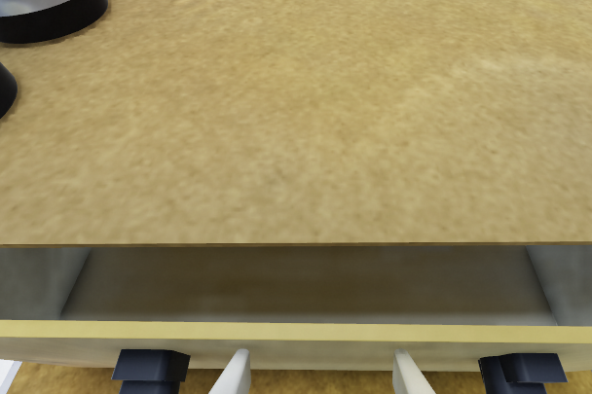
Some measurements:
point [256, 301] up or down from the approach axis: Down
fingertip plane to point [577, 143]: 2.3 cm
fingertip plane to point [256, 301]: 9.1 cm
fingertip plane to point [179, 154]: 1.6 cm
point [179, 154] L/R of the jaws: Left
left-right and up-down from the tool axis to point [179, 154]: 5.9 cm left; 8.6 cm up
